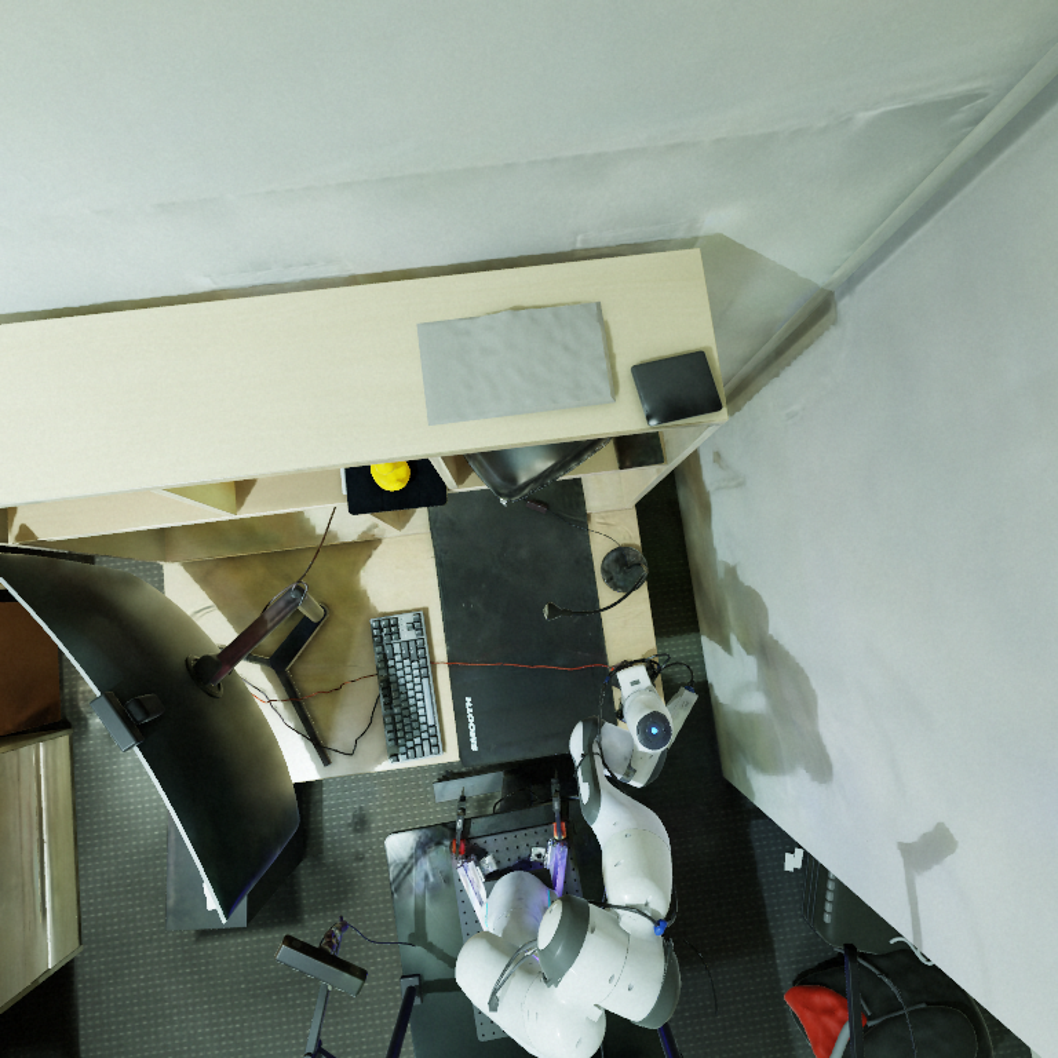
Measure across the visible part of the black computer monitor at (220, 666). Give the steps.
Physical span: about 49.0 cm
Edges: (111, 738), (318, 603)
Apparent span = sqrt((318 - 111)^2 + (738 - 603)^2) = 247 px
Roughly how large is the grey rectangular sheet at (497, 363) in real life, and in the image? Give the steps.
Physical span: about 25.1 cm
Edges: (423, 373), (607, 350)
Apparent span = sqrt((607 - 423)^2 + (373 - 350)^2) = 185 px
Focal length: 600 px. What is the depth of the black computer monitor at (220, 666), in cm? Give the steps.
Distance = focal length * physical span / apparent span = 600 * 49.0 / 247 = 119.0 cm
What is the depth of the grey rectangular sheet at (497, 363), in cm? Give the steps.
Distance = focal length * physical span / apparent span = 600 * 25.1 / 185 = 81.4 cm
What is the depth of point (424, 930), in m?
1.48
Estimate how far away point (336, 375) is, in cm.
82.1
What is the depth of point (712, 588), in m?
2.08
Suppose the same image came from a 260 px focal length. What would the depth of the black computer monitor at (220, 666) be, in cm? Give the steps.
Distance = focal length * physical span / apparent span = 260 * 49.0 / 247 = 51.6 cm
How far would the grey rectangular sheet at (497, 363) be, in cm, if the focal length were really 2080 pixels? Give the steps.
Distance = focal length * physical span / apparent span = 2080 * 25.1 / 185 = 282.2 cm
